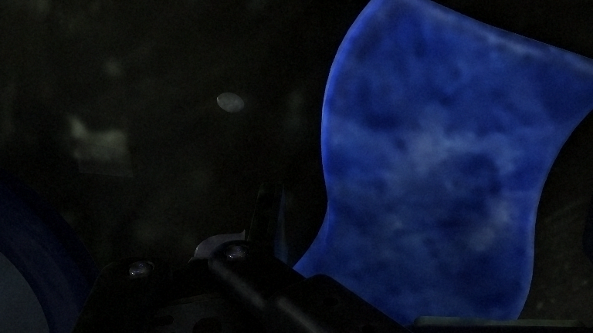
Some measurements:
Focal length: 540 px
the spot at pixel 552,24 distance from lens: 159 millimeters.
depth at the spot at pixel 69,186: 187 millimeters.
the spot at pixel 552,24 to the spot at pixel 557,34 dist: 3 millimeters.
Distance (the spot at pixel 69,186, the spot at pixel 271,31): 88 millimeters.
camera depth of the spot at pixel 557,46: 161 millimeters.
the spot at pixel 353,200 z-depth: 161 millimeters.
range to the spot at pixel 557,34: 160 millimeters.
